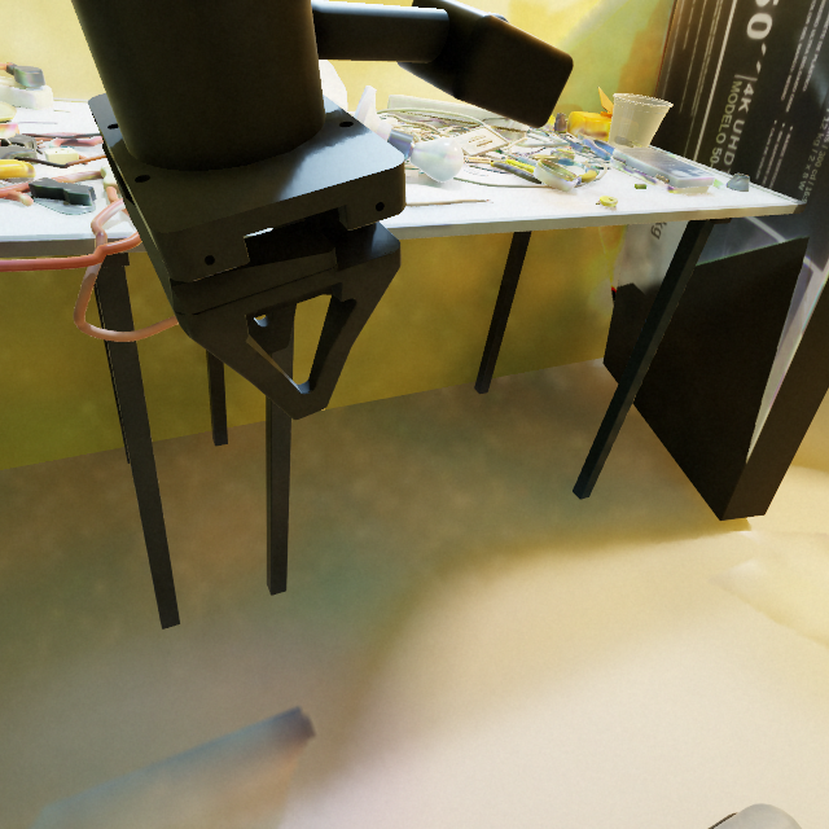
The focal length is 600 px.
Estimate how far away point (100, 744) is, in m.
0.91
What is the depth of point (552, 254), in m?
1.66
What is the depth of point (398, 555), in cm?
126.3
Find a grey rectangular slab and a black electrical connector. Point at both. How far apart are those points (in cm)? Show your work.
Grey rectangular slab: at (683, 179), depth ≈ 96.1 cm
Black electrical connector: at (43, 191), depth ≈ 61.7 cm
Gap in the image plane ≈ 84.7 cm
Depth gap = 96.1 - 61.7 = 34.4 cm
Total distance = √(gap in the image plane² + depth gap²) = √(84.7² + 34.4²) = 91.4 cm
